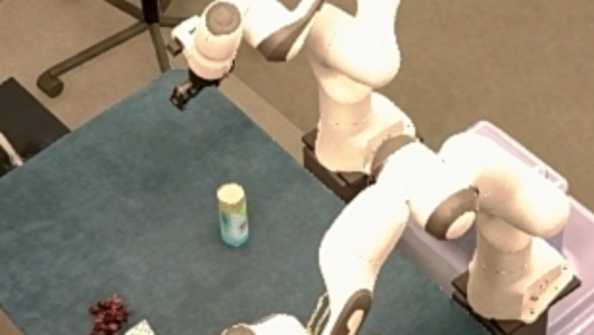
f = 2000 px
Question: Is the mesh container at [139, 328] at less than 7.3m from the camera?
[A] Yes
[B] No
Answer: A

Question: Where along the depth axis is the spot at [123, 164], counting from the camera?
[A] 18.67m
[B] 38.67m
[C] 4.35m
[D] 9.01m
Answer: C

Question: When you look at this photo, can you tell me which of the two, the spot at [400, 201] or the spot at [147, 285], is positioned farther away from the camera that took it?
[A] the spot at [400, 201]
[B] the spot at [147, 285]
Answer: B

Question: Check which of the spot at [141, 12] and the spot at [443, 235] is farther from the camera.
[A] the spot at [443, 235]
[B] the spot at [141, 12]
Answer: B

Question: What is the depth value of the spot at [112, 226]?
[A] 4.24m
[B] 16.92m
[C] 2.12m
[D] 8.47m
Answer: A

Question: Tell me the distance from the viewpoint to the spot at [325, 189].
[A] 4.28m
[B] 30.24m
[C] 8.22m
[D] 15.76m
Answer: A

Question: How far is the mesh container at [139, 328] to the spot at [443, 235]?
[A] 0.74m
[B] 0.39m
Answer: A

